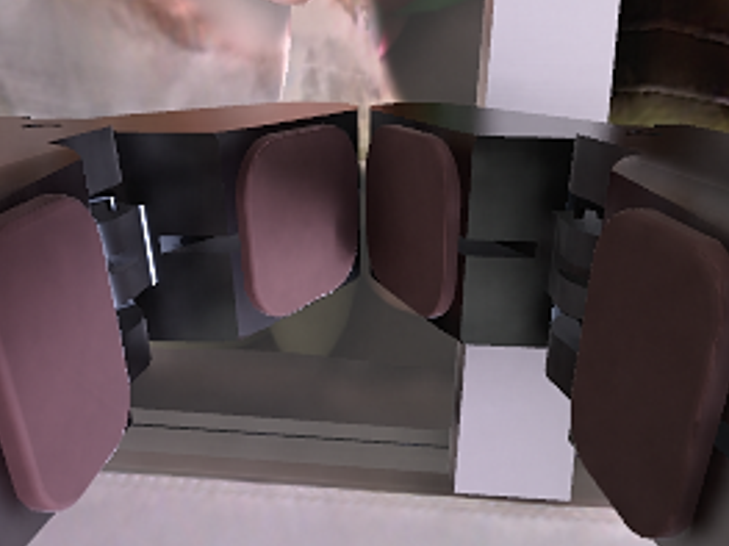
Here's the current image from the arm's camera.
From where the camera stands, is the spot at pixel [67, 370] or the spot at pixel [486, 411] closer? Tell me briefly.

Going with the spot at pixel [67, 370].

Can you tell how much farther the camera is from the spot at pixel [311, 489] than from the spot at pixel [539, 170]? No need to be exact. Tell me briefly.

Just about 5 centimetres.

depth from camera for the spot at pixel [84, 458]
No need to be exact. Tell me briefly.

Approximately 7 centimetres.

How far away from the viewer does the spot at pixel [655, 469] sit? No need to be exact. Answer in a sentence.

The spot at pixel [655, 469] sits about 6 centimetres away.

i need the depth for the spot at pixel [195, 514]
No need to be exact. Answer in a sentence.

The camera is 15 centimetres from the spot at pixel [195, 514].

